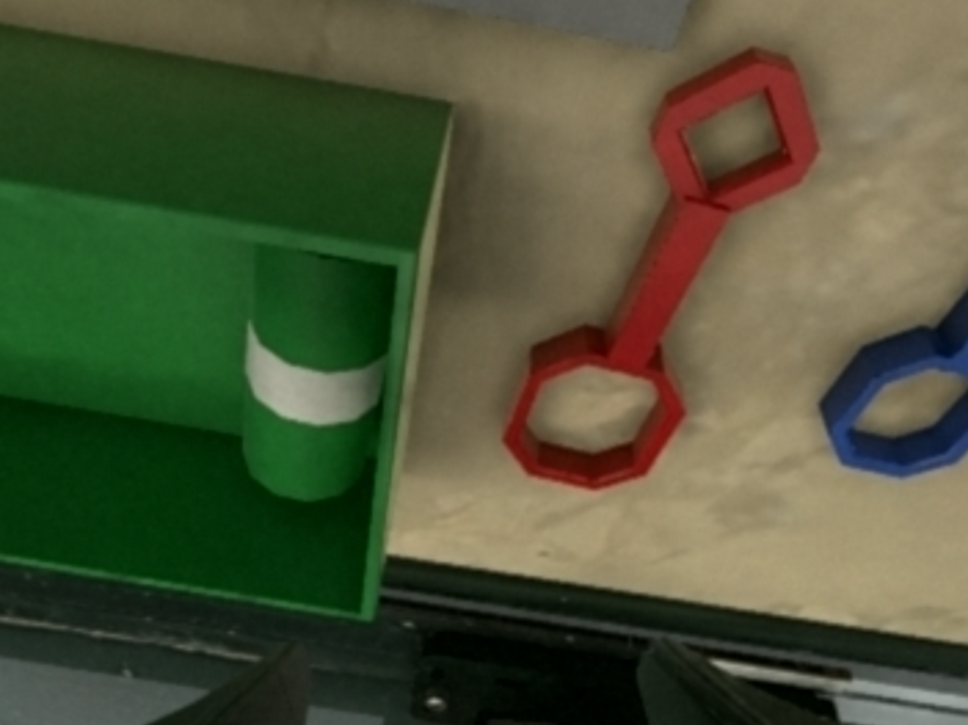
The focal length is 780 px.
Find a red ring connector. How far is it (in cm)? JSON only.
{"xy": [693, 238], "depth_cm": 20.1}
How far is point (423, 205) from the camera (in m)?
0.161
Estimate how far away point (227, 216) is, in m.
0.150
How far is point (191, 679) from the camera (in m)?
0.437
